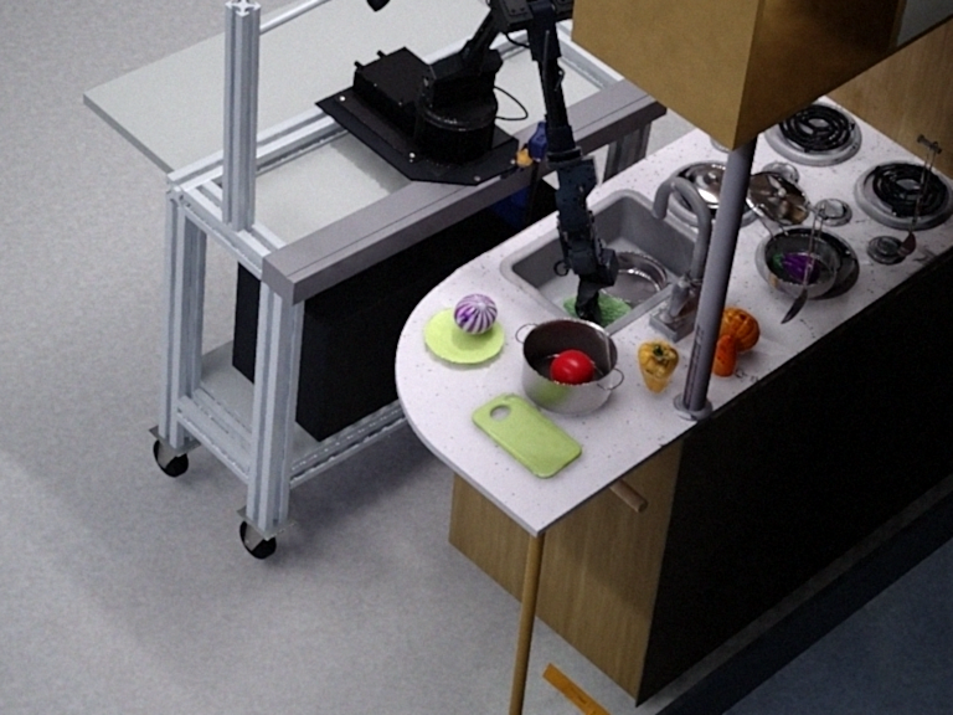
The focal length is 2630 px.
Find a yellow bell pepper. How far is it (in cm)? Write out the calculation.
Location: (665, 361)
Edge pixels: (657, 340), (657, 393)
Apparent span = 393 - 340 = 53 px
Actual span ≈ 6.5 cm
Distance from the camera = focal length · actual span / apparent span = 2630 · 6.5 / 53 = 322.5 cm
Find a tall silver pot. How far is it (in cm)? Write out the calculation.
Location: (535, 384)
Edge pixels: (521, 372), (617, 359)
Apparent span = √((617 - 521)² + (372 - 359)²) = 97 px
Actual span ≈ 11.6 cm
Distance from the camera = focal length · actual span / apparent span = 2630 · 11.6 / 97 = 314.5 cm
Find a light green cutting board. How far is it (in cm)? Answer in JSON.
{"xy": [536, 436], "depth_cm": 307.4}
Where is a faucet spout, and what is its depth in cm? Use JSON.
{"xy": [700, 214], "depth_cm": 313.1}
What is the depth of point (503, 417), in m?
3.104
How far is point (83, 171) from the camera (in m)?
4.168
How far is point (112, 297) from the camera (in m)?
3.967
